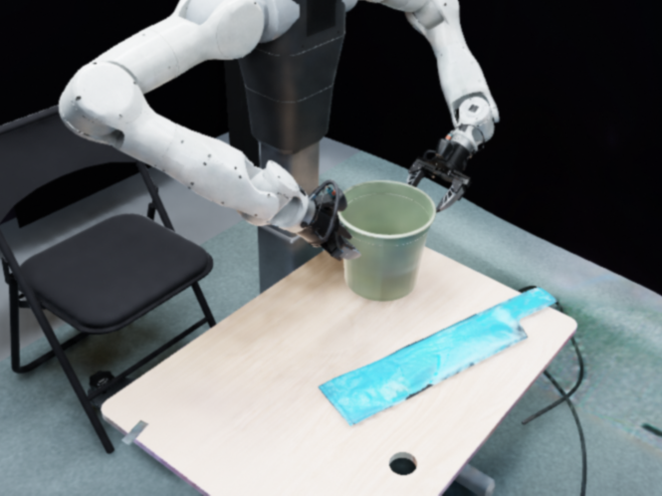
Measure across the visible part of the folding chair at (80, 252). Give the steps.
Physical size ≈ 54.3 cm
Edge pixels: (10, 333), (149, 174)
Size in the image = √((149 − 10)² + (333 − 174)²) = 211 px
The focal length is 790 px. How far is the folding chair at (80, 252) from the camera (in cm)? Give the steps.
Distance = focal length × physical size / size in the image = 790 × 54.3 / 211 = 203.3 cm
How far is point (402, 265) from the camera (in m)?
1.695
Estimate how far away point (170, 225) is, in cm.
222.1
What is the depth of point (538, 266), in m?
2.897
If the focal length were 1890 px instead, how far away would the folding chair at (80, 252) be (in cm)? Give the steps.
Distance = focal length × physical size / size in the image = 1890 × 54.3 / 211 = 486.4 cm
